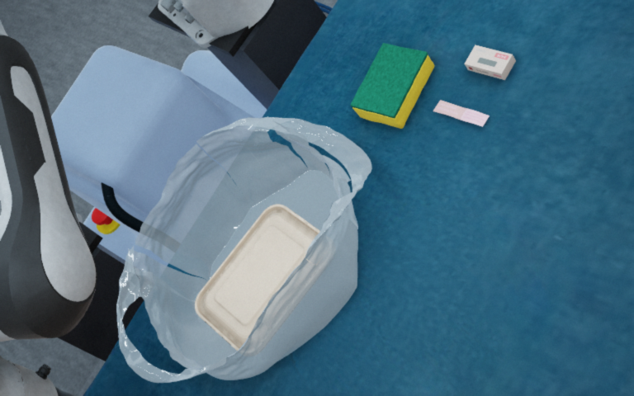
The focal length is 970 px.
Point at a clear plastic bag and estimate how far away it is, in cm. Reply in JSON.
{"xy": [295, 313], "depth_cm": 108.1}
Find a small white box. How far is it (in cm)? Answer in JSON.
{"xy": [503, 65], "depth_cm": 120.5}
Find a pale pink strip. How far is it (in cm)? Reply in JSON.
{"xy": [451, 110], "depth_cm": 122.6}
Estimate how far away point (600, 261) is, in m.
1.052
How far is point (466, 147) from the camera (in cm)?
119.5
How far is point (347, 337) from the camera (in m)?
1.154
